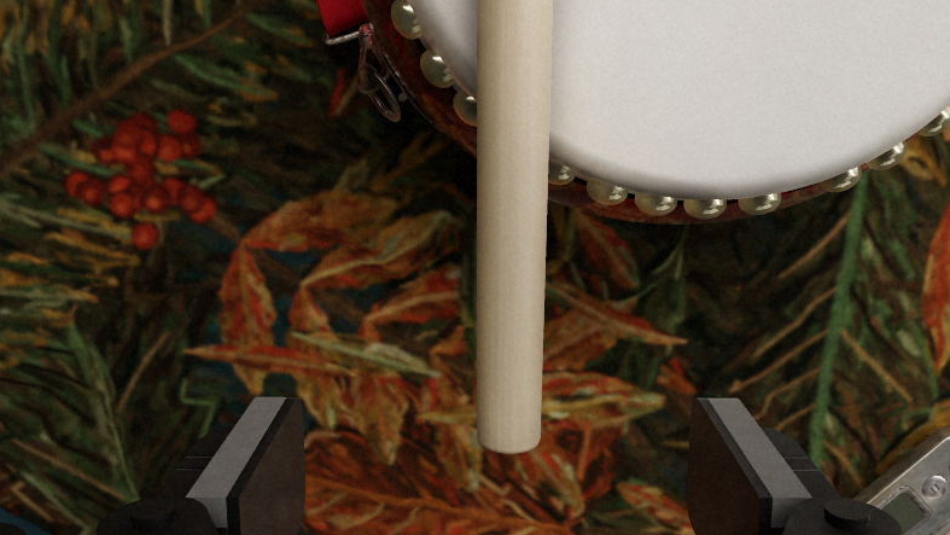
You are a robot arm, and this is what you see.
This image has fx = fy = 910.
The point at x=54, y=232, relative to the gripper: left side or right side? left
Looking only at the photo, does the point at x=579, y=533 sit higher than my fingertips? no
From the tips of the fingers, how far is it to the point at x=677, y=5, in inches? 4.4 in
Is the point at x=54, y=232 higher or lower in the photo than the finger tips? higher
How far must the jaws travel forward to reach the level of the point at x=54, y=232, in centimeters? 18.4 cm
